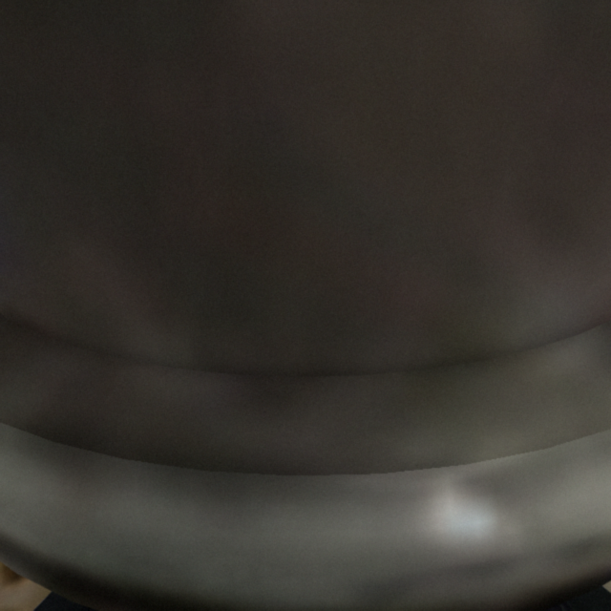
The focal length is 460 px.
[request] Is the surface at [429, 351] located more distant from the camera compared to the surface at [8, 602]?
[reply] No
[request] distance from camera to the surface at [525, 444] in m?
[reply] Around 0.033 m.
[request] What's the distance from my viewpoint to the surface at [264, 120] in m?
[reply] Maybe 0.028 m.
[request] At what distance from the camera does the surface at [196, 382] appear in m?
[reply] Estimated at 0.038 m.
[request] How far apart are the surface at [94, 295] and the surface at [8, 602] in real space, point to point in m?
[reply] It's about 0.127 m.
